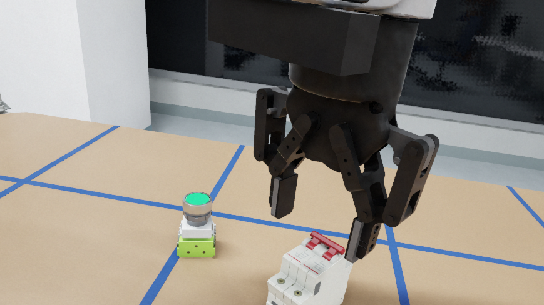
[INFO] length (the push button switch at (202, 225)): 7 centimetres
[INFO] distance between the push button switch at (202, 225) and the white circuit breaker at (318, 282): 15 centimetres
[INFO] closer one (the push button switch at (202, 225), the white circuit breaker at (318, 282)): The white circuit breaker
